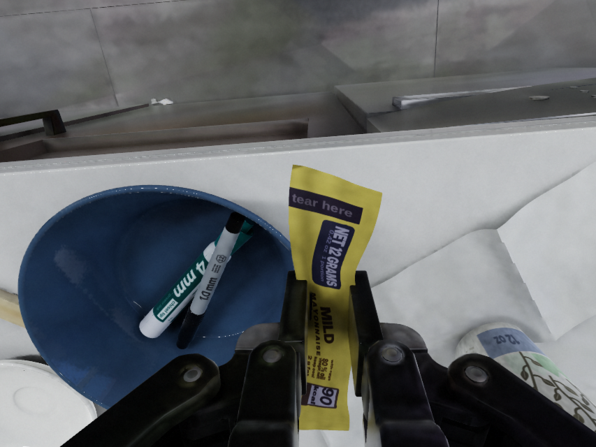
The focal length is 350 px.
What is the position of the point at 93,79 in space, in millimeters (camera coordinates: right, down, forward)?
(-573, -405, 1032)

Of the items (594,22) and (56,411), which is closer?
(56,411)

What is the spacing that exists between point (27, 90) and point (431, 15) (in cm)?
114.4

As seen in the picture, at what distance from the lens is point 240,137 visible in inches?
18.60

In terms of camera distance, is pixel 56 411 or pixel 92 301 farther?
pixel 56 411

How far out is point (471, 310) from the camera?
10.91 inches

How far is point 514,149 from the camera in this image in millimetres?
228

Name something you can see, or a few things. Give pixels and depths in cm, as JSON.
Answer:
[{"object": "felt pen", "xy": [207, 291], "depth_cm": 23.8}]

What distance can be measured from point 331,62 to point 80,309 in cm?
92.7

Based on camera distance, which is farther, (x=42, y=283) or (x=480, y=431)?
(x=42, y=283)

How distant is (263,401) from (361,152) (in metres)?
0.186

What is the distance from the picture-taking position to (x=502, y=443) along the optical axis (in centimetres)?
8.2

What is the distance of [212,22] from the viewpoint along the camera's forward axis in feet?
3.143

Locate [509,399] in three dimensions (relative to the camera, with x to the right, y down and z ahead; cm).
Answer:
(4.5, 3.7, 7.3)

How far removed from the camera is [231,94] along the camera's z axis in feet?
3.379

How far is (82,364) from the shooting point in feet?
0.793

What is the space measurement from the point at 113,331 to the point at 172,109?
0.634 metres

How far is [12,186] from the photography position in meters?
0.253
